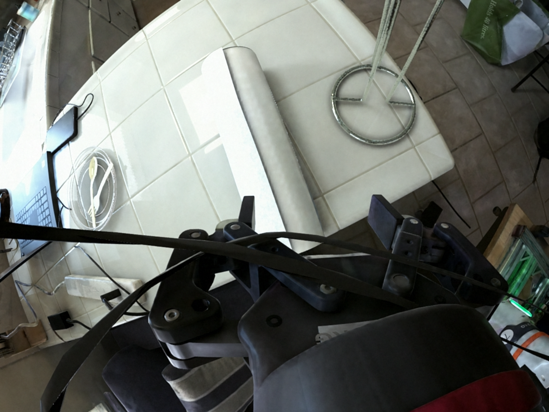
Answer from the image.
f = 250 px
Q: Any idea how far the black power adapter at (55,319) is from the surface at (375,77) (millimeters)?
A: 928 millimetres
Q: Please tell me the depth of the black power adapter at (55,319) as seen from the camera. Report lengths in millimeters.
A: 458 millimetres
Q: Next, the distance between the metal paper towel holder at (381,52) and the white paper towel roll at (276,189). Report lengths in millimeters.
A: 182 millimetres
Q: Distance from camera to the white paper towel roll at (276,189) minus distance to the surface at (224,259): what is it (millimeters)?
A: 157 millimetres
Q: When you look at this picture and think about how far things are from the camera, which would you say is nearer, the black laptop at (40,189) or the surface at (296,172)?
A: the surface at (296,172)
